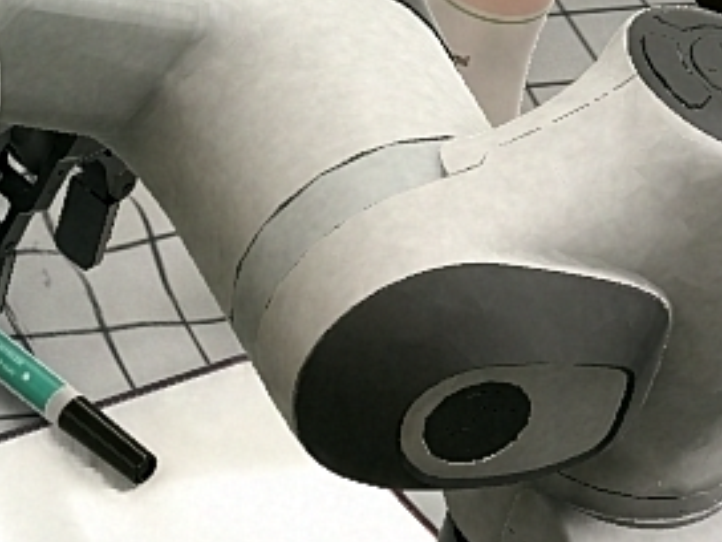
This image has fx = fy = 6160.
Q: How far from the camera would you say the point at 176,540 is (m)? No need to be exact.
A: Approx. 2.5m
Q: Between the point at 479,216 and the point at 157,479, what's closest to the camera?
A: The point at 479,216
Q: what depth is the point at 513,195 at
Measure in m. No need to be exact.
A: Approx. 1.7m
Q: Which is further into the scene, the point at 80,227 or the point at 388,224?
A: The point at 80,227
